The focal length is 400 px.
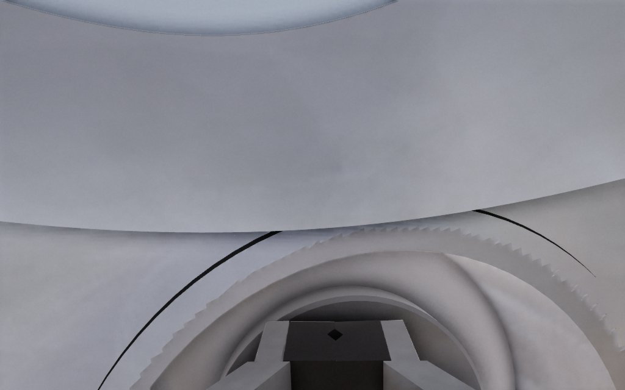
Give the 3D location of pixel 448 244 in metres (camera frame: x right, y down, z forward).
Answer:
(0.023, 0.008, 0.068)

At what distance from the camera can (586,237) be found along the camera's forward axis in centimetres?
7.2

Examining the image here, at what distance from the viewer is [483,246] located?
0.069 m

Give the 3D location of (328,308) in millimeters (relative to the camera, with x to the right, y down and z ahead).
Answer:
(4, 26, 91)

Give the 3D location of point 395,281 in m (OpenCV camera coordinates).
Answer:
(0.021, 0.022, 0.104)

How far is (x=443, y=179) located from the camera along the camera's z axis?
41 mm

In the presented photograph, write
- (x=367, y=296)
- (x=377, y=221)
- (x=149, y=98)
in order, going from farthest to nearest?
(x=367, y=296), (x=377, y=221), (x=149, y=98)

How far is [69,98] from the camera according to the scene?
0.019 meters

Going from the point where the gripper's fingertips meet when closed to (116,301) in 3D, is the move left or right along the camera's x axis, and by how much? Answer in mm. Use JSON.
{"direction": "left", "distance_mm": 33}

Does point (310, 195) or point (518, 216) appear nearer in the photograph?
point (310, 195)

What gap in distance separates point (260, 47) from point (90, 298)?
0.054 m

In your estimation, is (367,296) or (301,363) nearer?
(301,363)

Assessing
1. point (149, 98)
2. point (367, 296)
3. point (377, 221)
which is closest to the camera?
point (149, 98)

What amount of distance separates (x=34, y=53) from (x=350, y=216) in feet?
0.128

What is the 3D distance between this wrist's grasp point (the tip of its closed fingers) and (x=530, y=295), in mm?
42

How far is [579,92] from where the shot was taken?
0.085 ft

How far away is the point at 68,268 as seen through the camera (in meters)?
0.057

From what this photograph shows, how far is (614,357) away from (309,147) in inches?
3.14

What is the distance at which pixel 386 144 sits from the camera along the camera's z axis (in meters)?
0.030

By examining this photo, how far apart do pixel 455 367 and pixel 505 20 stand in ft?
0.310

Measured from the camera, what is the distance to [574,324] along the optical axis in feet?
0.241

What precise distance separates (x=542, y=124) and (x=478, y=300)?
0.291 ft

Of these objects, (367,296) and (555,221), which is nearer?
(555,221)

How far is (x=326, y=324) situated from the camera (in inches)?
3.27

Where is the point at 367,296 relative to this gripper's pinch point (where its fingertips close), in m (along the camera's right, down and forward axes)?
(0.008, -0.011, 0.003)
